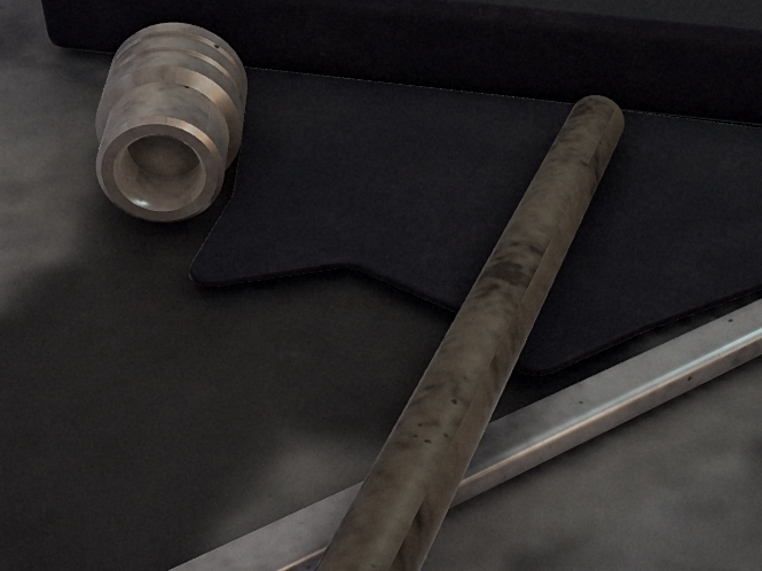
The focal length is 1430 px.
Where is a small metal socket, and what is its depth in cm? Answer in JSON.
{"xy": [152, 96], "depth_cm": 17.4}
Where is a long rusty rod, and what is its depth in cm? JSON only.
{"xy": [485, 334], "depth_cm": 13.6}
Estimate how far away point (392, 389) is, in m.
0.152
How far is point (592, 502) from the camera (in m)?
0.138
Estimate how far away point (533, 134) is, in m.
0.195
